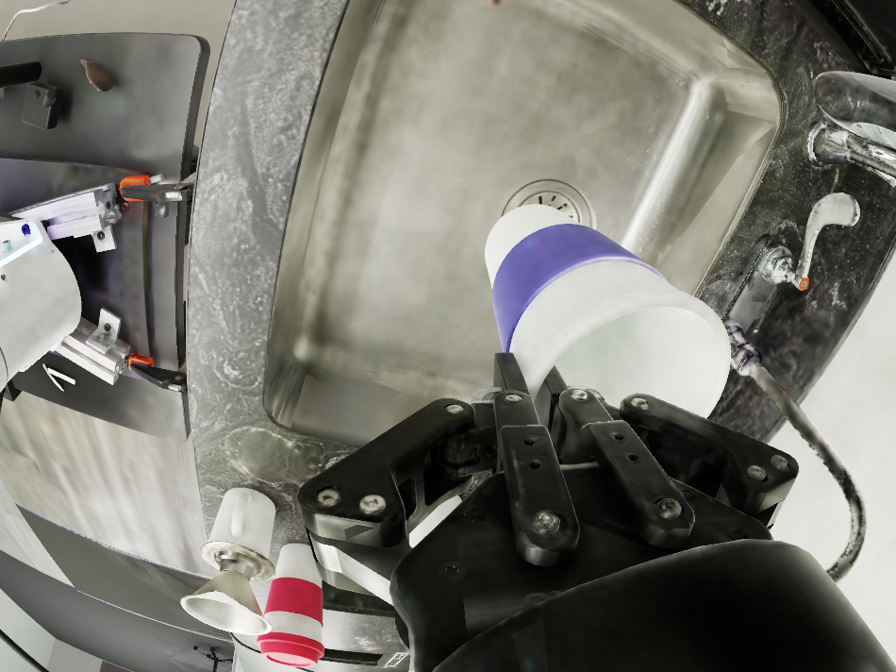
whats the distance to the small faucet near [895, 173] from the gripper fingers
Answer in centimeters.
38.5
Sideways, where's the white mug near [241, 526] compared to the fingertips in centimeters? Count left as positive.
+26.6
If the end effector travels 5.9 cm straight along where it's pointed, does it stop short of the silver metal coffee dripper near [221, 599]? (Y/N)
Y
Before grasping the silver metal coffee dripper near [221, 599], what lateral and vertical alignment move is needed in centimeters? Use signs: + is left and down.
(+26.6, +29.5)
Estimate the vertical offset, in the tool frame, from the end-effector axis to the white mug near [241, 526]. Answer in centimeters. Use signs: + is down.
+27.3
